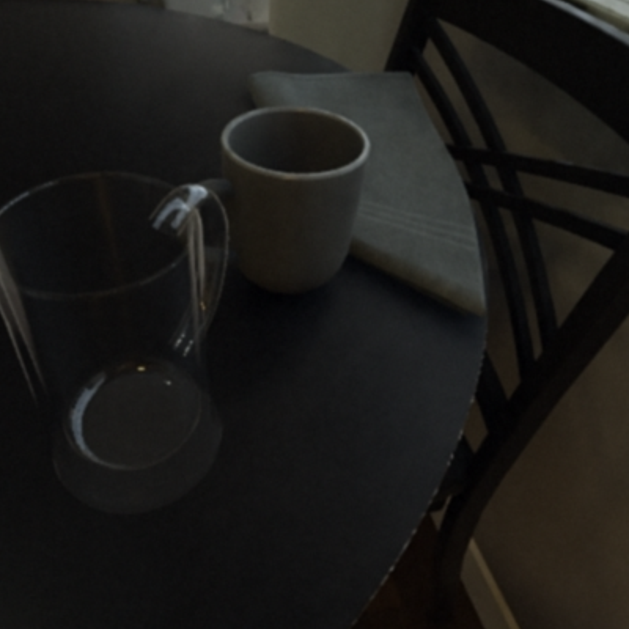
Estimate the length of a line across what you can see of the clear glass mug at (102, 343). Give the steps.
Physical size ≈ 15.8 cm
Edges: (102, 171), (102, 510)
Apparent size = 510 - 171 = 339 px
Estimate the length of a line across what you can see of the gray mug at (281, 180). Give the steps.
Physical size ≈ 12.4 cm
Edges: (256, 284), (300, 107)
Apparent size = sqrt((300 - 256)^2 + (284 - 107)^2) = 182 px
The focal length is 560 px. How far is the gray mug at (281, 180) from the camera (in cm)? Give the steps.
Depth = focal length * physical size / apparent size = 560 * 12.4 / 182 = 38.2 cm
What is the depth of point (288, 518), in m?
0.280
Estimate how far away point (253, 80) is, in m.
0.625
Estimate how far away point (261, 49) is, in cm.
76.1
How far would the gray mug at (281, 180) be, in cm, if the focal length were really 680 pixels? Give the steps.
Depth = focal length * physical size / apparent size = 680 * 12.4 / 182 = 46.3 cm
